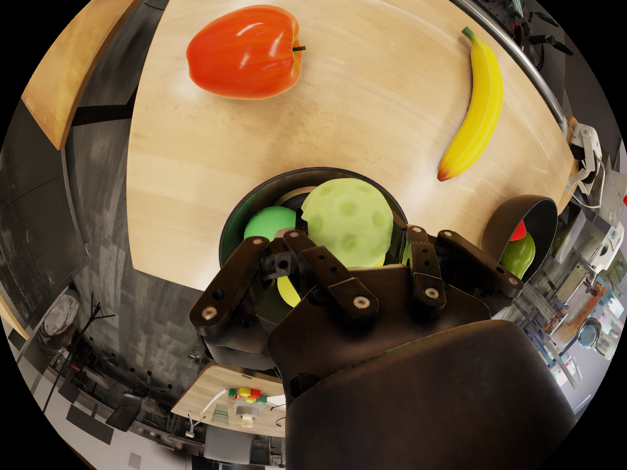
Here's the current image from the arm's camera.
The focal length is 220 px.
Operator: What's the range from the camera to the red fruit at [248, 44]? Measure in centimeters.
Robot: 9.1
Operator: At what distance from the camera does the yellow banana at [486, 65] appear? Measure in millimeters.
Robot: 133
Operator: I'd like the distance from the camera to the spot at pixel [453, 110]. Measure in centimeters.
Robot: 18.5
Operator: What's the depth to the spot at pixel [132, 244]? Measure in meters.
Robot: 0.224
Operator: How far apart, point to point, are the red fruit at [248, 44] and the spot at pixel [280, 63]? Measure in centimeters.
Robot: 2.4
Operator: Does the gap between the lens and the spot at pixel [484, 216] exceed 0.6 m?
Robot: No.
